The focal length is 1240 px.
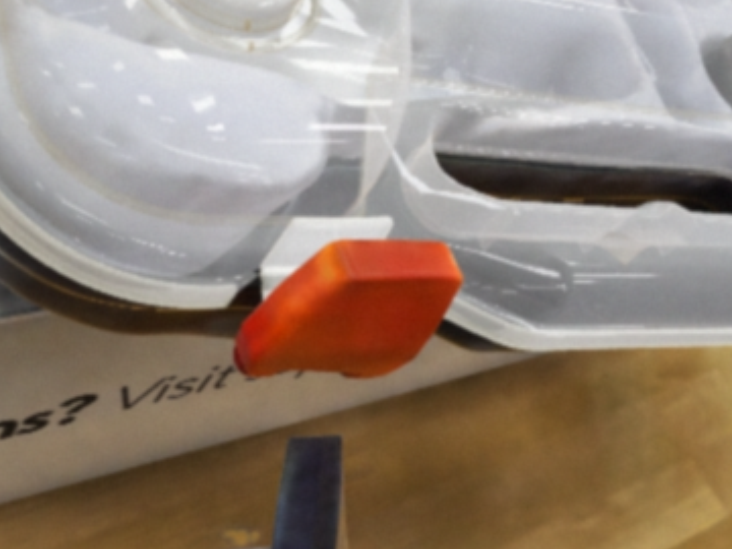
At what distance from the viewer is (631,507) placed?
0.449 m

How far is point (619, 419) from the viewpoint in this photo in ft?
1.544

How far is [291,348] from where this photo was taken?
0.695 feet

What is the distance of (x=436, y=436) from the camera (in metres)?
0.426

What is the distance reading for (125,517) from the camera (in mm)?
359

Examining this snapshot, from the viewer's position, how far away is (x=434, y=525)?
405mm

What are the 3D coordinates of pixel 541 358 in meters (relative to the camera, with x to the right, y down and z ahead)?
(0.067, 0.032, 0.470)

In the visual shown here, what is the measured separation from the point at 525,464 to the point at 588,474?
1.07 inches

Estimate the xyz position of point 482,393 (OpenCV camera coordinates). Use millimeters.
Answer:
(42, 43, 447)

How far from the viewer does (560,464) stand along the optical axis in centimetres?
44.5

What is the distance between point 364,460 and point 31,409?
14.1 centimetres

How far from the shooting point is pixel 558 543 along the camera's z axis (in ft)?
1.393

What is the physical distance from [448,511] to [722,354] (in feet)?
0.557

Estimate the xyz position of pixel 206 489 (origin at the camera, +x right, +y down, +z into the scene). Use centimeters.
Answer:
(-4.8, 6.5, 37.5)

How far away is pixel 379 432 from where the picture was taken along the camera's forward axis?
41.6cm

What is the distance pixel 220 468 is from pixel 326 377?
44mm
